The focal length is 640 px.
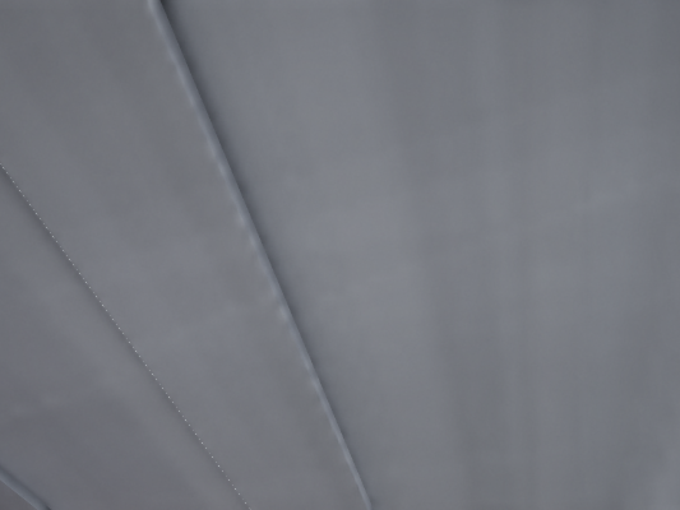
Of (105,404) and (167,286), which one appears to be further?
(105,404)

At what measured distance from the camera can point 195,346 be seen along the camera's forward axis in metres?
0.357

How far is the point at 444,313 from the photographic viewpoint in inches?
12.42

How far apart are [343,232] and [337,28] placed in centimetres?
9.6

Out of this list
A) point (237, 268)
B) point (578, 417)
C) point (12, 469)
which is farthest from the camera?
point (12, 469)

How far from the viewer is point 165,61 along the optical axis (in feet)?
0.749

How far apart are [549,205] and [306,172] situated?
0.099 meters

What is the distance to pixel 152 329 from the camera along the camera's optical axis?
35.2 cm

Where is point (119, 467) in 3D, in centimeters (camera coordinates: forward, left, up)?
(51.4, 17.7, -17.0)

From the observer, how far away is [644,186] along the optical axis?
244 millimetres

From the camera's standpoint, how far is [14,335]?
39.4 cm

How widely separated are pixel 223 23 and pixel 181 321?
172mm

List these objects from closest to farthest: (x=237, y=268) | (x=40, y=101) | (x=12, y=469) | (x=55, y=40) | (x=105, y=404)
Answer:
(x=55, y=40), (x=40, y=101), (x=237, y=268), (x=105, y=404), (x=12, y=469)

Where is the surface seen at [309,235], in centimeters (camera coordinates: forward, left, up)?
(29.1, 1.4, 0.9)

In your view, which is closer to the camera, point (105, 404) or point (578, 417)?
point (578, 417)

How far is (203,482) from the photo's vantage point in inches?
20.07

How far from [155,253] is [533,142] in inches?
7.02

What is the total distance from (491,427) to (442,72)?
0.240 meters

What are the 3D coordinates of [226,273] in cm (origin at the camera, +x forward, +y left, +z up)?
(30.7, 5.5, -0.9)

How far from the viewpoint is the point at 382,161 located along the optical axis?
25.5 cm

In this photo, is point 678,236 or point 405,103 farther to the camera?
point 678,236

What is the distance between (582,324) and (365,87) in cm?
16.0

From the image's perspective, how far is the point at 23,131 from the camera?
0.263m
